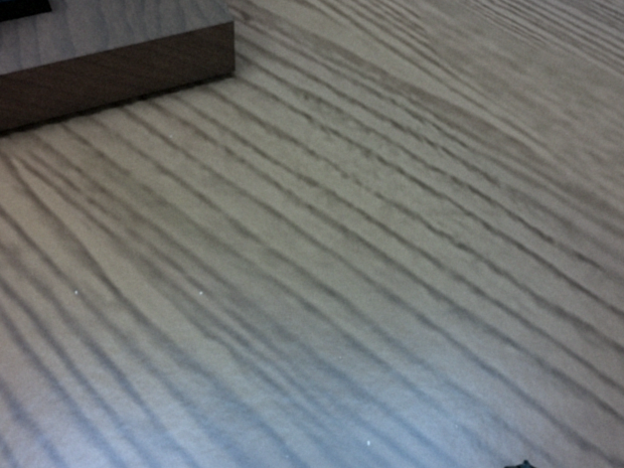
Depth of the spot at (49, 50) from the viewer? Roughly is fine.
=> 17 cm.
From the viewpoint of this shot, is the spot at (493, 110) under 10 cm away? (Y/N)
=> N.
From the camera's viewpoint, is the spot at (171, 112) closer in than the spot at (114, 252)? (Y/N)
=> N.
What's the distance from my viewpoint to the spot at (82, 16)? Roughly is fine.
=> 18 cm.
